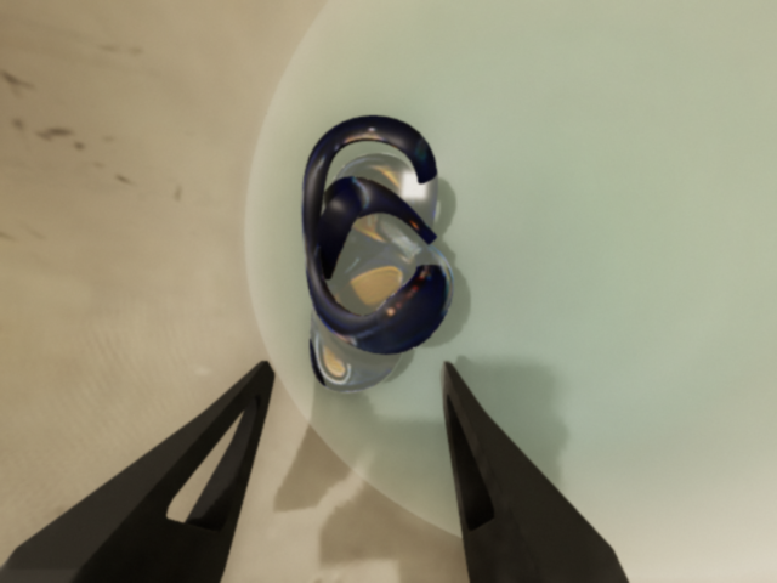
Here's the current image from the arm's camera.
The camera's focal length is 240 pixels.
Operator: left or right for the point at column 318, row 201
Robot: Left
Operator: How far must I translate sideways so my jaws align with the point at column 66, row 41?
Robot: 10.3cm to the left
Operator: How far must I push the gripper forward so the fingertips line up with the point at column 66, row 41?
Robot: 5.6cm
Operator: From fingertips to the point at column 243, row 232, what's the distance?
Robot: 10.3cm
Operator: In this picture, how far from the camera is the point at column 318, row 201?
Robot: 10.9cm
